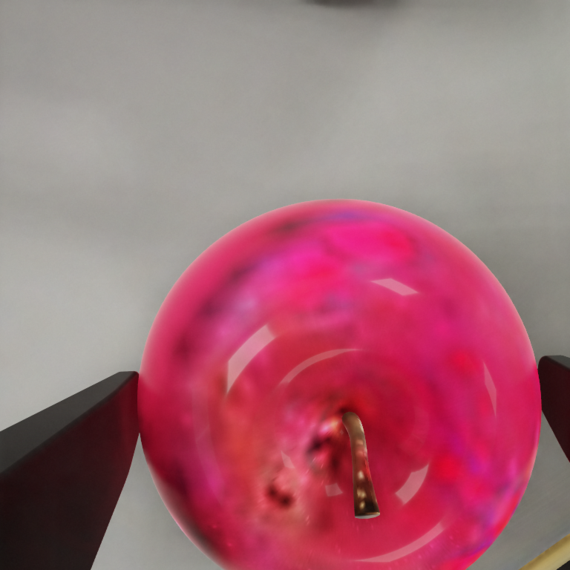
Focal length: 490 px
For the fingertips to be even with the surface at column 451, row 210, the arm must advance 51 millimeters.
The surface at column 133, row 154 lies roughly 90 millimeters from the fingertips.
Ignoring sideways offset, the surface at column 531, row 113 is ahead of the fingertips along the approach axis by 59 millimeters.
